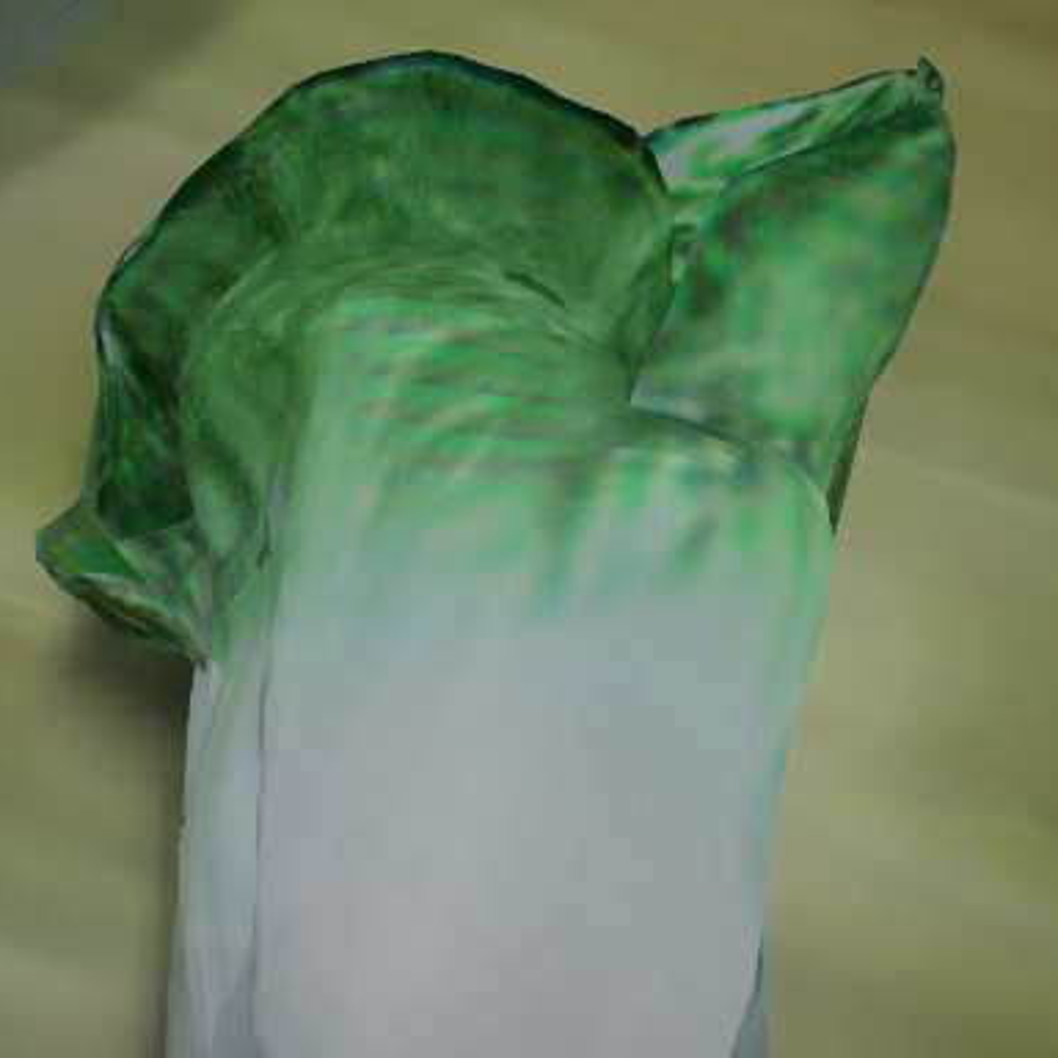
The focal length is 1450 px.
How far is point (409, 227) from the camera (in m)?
0.191
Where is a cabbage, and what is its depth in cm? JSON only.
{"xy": [571, 618], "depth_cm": 16.1}
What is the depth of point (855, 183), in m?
0.162
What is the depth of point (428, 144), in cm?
18.8
